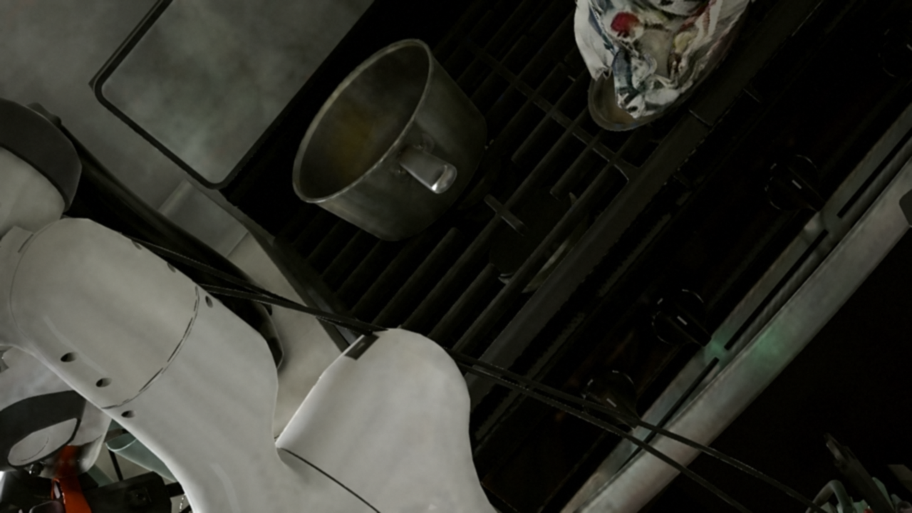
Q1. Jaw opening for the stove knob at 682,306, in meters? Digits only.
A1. 0.05

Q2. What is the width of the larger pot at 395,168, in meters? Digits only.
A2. 0.17

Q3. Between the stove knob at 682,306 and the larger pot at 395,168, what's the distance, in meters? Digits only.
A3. 0.33

